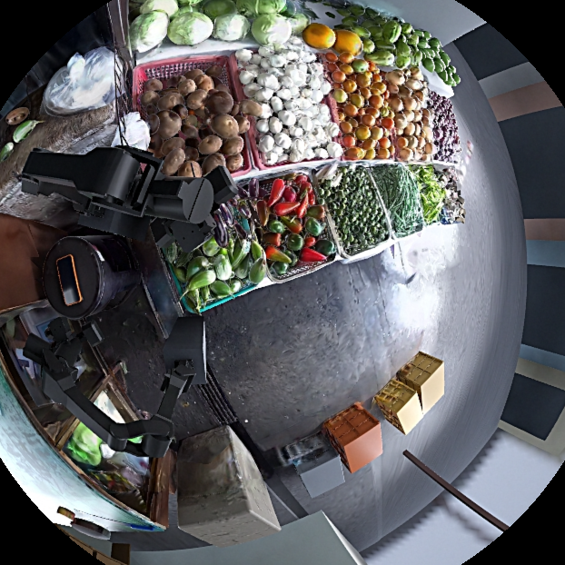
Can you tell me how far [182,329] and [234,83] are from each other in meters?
0.940

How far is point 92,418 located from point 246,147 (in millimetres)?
740

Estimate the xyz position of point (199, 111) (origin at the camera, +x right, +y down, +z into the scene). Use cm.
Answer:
(-21.8, -44.8, 45.4)

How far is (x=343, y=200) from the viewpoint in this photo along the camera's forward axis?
0.806m

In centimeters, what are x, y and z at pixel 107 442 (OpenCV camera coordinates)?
(-31.4, 28.6, 25.1)

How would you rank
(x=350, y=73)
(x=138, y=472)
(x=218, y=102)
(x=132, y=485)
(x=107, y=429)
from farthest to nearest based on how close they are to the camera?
(x=138, y=472), (x=132, y=485), (x=350, y=73), (x=218, y=102), (x=107, y=429)

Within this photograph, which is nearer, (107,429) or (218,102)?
(107,429)

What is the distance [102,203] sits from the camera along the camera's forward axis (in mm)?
195

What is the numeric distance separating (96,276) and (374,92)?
1178 millimetres

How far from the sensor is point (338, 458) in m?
1.188

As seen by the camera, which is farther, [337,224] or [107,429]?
[337,224]

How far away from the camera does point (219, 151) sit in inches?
21.51

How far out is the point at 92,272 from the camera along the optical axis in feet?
1.897

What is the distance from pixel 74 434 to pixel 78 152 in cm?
105.5

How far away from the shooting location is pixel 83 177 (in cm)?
17.8

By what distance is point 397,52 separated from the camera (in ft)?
1.845

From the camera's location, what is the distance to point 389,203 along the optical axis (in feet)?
3.007
